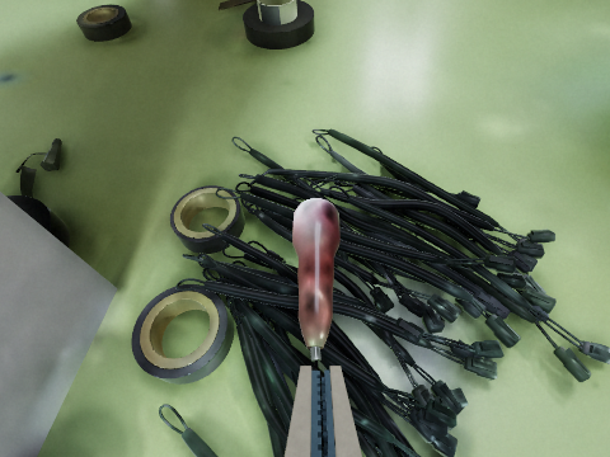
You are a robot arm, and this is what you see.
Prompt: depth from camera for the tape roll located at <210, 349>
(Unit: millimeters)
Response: 186

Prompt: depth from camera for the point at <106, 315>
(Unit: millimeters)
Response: 220

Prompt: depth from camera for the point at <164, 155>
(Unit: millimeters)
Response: 298

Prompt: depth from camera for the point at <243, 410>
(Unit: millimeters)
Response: 184

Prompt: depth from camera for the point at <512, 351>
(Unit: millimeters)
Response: 192

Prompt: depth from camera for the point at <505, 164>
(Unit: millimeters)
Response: 270

